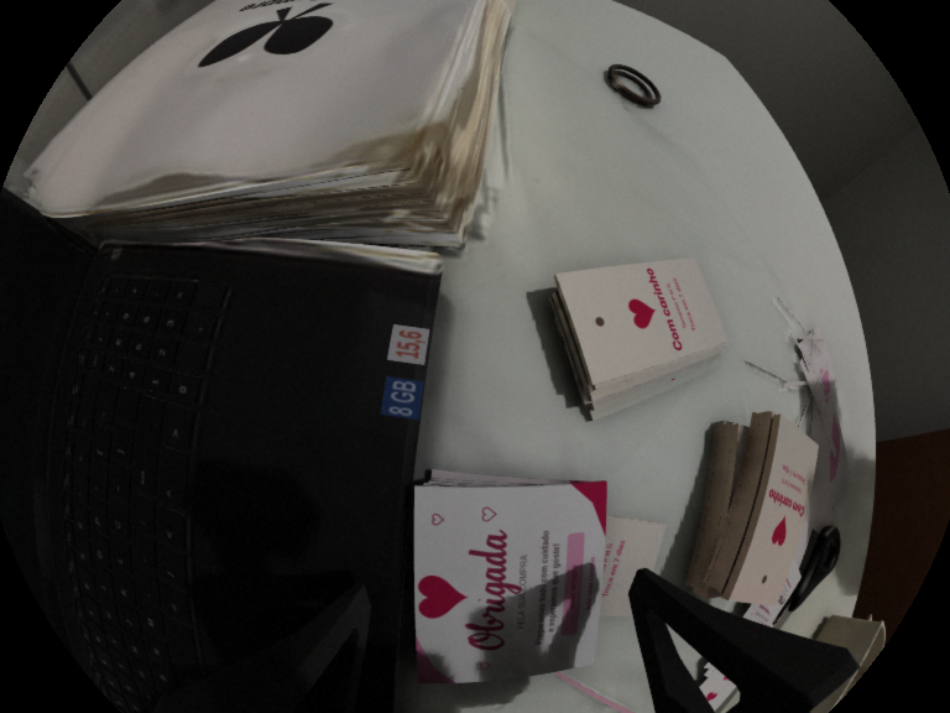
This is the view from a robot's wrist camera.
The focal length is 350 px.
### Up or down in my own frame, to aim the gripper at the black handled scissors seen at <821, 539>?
Down.

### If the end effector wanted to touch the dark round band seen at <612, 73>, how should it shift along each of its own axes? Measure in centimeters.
Right: 11.2 cm / up: 29.1 cm / forward: 19.2 cm.

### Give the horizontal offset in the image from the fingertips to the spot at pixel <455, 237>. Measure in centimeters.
Left: 1.8 cm.

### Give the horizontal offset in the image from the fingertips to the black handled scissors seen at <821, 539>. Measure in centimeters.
Right: 24.7 cm.

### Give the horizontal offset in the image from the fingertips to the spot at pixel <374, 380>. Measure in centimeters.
Left: 4.6 cm.

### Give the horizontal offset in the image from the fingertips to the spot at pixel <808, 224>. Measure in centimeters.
Right: 35.7 cm.

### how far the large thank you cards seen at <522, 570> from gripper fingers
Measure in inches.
~0.6 in.

